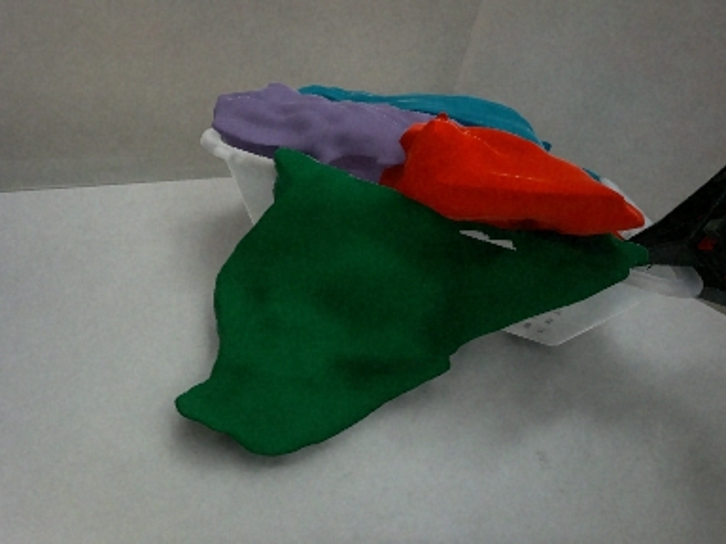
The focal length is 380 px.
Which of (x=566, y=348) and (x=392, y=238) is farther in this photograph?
(x=566, y=348)

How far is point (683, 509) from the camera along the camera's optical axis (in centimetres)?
21.2

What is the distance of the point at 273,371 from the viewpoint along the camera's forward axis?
20.1 cm

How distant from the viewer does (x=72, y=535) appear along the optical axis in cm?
15.2

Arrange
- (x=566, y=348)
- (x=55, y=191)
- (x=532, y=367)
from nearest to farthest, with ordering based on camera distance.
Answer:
(x=532, y=367) < (x=566, y=348) < (x=55, y=191)

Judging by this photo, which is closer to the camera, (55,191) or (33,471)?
(33,471)

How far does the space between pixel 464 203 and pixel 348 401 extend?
0.13 m

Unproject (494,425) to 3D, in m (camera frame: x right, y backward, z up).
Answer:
(0.082, -0.234, -0.096)

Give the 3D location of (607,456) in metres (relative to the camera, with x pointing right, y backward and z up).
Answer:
(0.153, -0.232, -0.115)

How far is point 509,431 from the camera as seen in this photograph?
0.764 ft

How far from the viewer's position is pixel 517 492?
0.20 meters

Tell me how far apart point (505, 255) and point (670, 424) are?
7.06 inches

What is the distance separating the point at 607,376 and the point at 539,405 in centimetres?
8.2

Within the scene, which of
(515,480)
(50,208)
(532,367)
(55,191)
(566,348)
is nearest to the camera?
(515,480)

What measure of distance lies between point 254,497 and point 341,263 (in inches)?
4.97

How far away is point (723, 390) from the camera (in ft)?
1.01

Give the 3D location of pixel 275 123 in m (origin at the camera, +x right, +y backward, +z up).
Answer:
(-0.067, -0.290, 0.114)

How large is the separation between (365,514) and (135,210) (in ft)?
1.09

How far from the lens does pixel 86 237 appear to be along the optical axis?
0.31 meters

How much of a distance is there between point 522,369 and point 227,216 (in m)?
0.31

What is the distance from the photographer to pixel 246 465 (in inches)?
7.35

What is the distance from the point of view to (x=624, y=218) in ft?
0.60

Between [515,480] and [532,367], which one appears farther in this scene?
[532,367]
